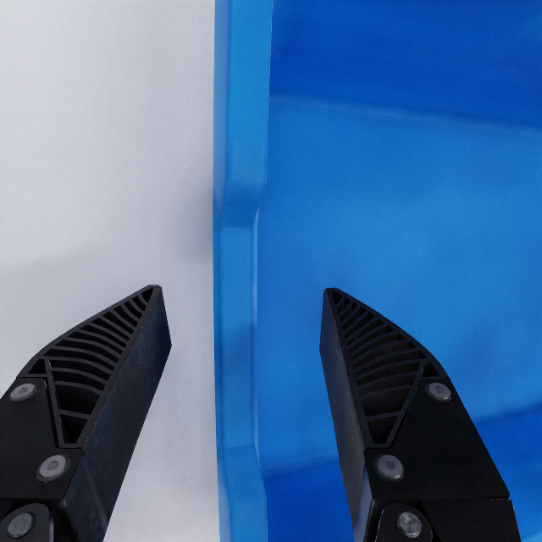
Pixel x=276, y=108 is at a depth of 0.18 meters.
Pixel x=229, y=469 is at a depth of 0.12 meters.
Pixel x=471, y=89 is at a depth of 0.19 meters.
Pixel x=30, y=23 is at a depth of 0.15 meters.
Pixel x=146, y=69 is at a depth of 0.16 meters.
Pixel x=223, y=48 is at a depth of 0.10 meters.
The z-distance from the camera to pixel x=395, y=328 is 0.11 meters.
